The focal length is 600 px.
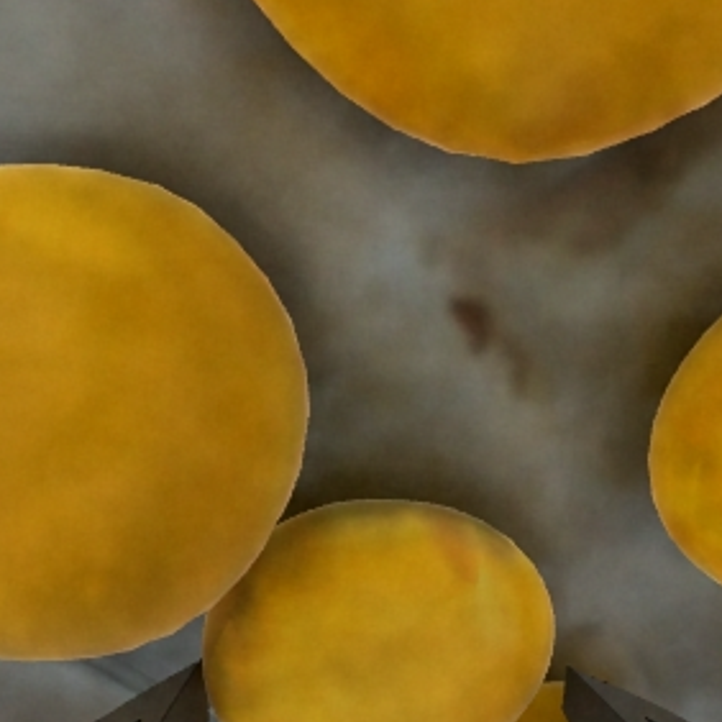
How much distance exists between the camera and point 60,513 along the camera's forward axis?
64mm

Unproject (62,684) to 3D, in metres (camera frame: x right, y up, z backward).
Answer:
(-0.074, -0.081, -0.144)

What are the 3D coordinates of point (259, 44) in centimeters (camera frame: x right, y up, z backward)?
(-1.3, 4.1, -8.2)

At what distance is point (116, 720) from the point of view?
98 mm

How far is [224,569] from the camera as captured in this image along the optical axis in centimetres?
8.3

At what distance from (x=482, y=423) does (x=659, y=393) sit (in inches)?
1.28

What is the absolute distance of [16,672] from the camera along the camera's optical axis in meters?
0.14

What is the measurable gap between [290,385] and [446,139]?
3.6 cm

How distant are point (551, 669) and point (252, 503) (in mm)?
119

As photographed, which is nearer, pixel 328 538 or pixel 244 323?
pixel 244 323

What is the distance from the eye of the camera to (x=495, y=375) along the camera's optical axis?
109 mm

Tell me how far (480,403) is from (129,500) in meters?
0.07

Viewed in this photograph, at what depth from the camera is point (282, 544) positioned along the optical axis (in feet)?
0.35

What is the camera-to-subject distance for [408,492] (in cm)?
12.3

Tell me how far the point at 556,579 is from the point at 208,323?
10.8 cm

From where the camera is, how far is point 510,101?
5.6 centimetres

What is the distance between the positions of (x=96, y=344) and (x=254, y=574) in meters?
0.06

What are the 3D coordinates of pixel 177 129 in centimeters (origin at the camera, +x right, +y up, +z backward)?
(-2.6, 3.2, -8.8)

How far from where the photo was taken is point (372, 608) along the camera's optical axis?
0.10 m
